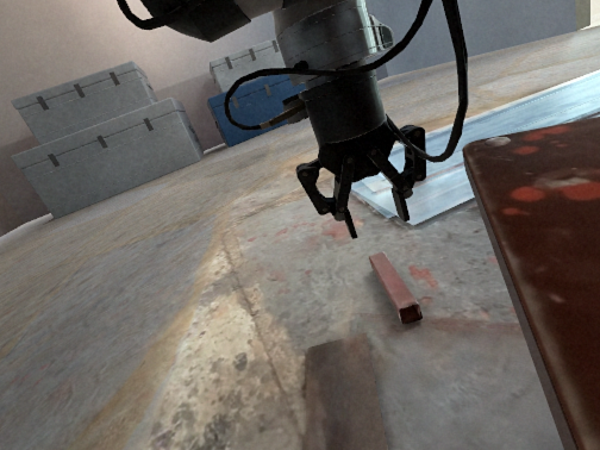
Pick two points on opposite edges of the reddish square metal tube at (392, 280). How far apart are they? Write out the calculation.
Real size ≈ 10.5 cm
Endpoints: (377, 253), (414, 321)
Size in pixels = √((414 − 377)² + (321 − 253)²) = 77 px
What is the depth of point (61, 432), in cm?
35.1
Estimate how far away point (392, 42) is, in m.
0.296
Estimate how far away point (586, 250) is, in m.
0.101
